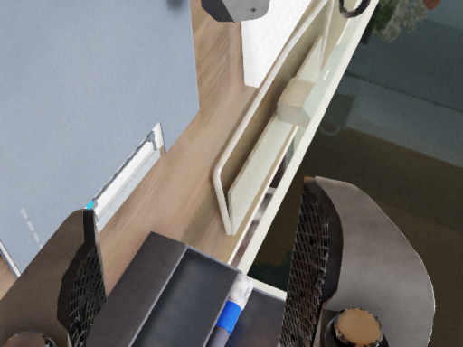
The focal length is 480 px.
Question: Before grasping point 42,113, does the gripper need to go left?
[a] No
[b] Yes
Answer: [b] Yes

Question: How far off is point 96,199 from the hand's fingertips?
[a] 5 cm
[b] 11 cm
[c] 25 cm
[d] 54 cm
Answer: [c] 25 cm

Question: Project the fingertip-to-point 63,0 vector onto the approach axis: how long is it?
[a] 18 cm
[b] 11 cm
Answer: [a] 18 cm

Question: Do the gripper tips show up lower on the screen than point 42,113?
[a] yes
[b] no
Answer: [a] yes

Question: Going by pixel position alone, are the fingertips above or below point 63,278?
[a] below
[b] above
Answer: [b] above

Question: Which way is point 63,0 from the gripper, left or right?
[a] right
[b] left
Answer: [b] left

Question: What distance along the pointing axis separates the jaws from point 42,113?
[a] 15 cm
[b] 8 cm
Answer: [a] 15 cm

